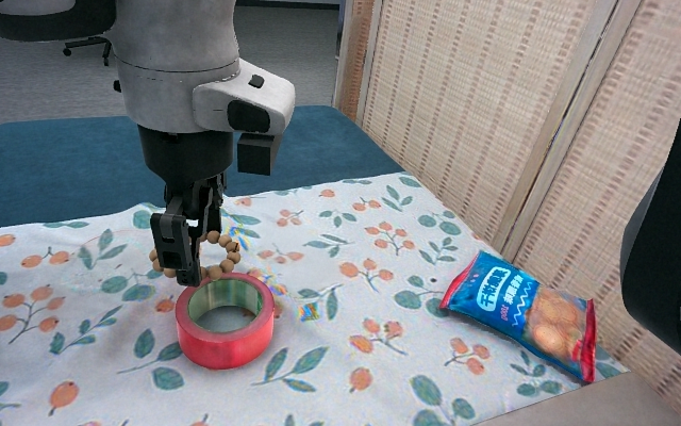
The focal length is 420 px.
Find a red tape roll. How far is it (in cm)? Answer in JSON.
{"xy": [244, 351], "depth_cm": 43.1}
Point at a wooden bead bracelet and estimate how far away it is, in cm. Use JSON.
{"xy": [230, 261], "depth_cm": 43.0}
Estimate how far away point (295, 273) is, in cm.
56.4
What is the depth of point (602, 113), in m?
0.596
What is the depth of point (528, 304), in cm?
51.3
